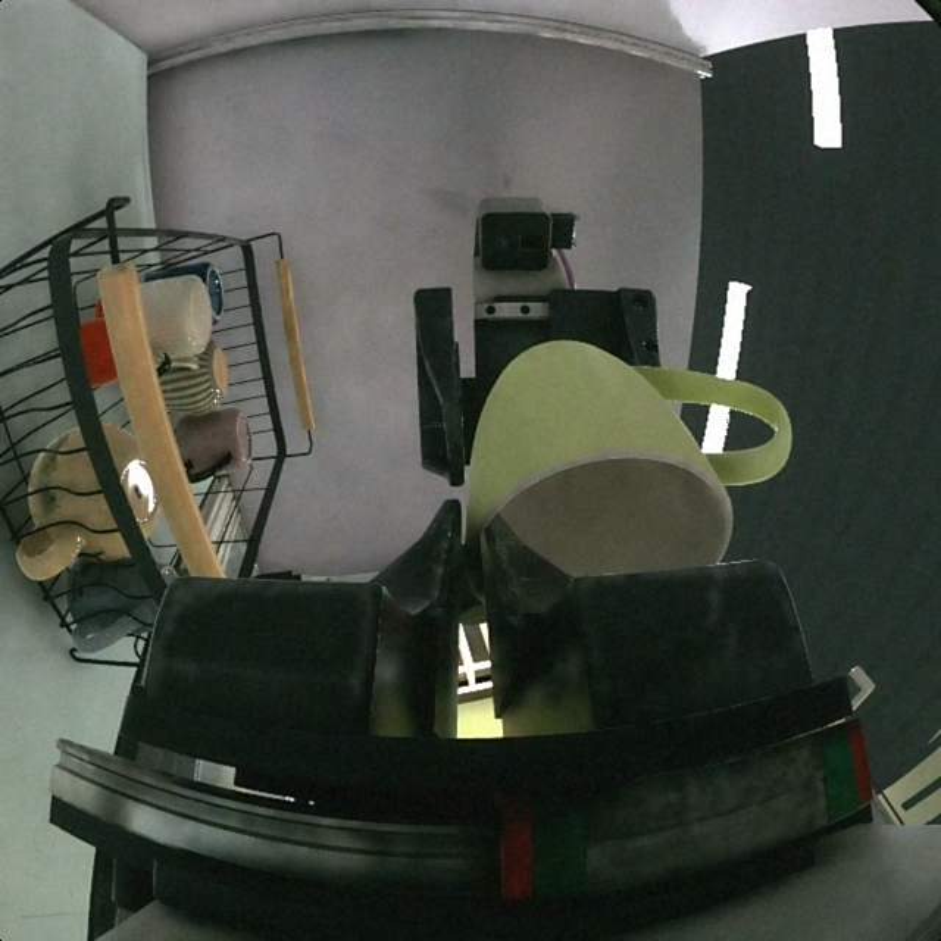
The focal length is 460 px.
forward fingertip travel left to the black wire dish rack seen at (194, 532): 1 inch
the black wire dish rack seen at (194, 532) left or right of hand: left
